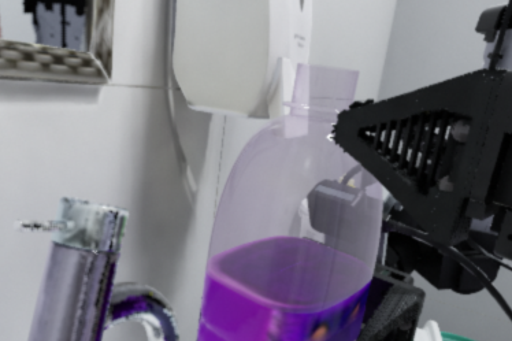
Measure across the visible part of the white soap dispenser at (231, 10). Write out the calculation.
True size: about 12.9 cm
Endpoints: (172, 10), (311, 10)
Size in the image = 311 - 172 = 139 px
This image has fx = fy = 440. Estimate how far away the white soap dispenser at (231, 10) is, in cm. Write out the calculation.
Distance from the camera = focal length * true size / size in the image = 440 * 12.9 / 139 = 40.8 cm
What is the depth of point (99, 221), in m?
0.188
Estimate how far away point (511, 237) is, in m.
0.162
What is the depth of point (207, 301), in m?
0.263
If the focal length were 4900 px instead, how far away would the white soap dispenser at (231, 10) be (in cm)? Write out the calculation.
Distance from the camera = focal length * true size / size in the image = 4900 * 12.9 / 139 = 454.7 cm
